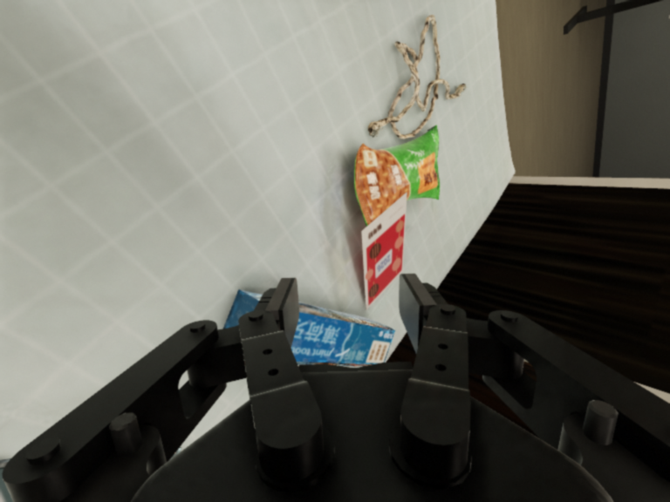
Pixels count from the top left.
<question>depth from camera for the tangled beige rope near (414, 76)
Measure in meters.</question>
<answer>0.385 meters from the camera.</answer>
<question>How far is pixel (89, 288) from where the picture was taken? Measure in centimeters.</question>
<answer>Approximately 22.5 centimeters.</answer>
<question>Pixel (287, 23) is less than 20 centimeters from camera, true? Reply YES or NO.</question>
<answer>NO</answer>
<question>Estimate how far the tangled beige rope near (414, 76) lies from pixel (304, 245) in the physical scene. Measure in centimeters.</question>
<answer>The distance is about 24.4 centimeters.</answer>
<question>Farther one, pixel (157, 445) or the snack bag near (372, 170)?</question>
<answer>The snack bag near (372, 170), it's more distant.</answer>
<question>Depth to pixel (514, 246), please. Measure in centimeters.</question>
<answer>Roughly 91.3 centimeters from the viewpoint.</answer>
